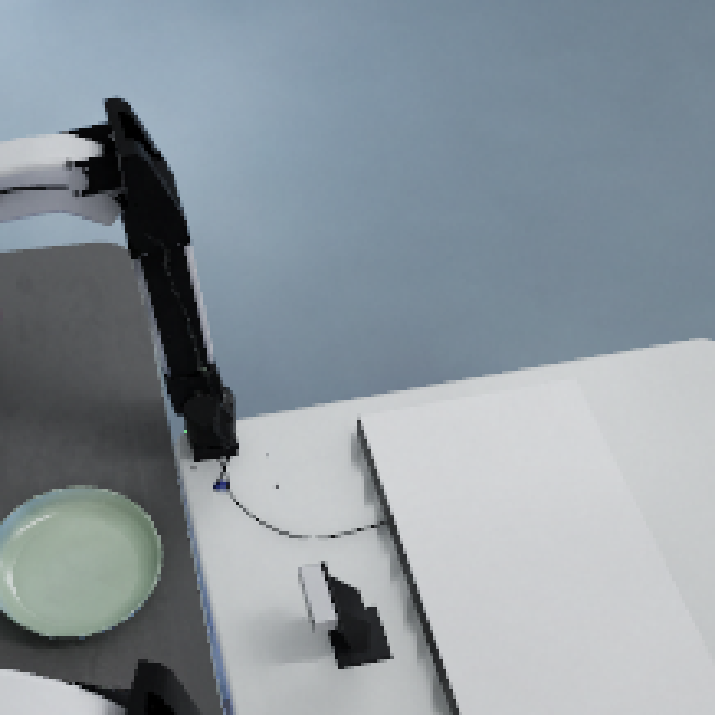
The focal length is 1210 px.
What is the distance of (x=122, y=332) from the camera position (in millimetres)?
1577

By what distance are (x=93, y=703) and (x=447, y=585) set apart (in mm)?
598

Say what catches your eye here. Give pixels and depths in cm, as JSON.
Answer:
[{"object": "green plate", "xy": [90, 536], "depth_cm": 135.5}]

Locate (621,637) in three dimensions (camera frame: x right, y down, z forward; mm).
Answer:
(277, 295, 1276)

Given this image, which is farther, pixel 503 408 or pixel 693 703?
pixel 503 408

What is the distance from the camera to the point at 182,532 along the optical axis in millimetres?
1373

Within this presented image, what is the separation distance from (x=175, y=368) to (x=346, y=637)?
34.2 cm

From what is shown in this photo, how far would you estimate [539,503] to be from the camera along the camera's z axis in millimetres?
1387

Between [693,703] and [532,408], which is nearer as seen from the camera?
[693,703]

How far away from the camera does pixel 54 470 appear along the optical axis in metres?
1.418

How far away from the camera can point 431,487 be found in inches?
54.85

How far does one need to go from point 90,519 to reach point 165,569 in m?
0.111

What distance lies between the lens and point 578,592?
131.1 cm

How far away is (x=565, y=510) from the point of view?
54.43 inches

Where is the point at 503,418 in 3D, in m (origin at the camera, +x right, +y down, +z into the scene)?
(0.172, 0.075, 1.467)

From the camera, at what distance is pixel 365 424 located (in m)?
1.449

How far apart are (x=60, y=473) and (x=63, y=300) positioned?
0.952 ft
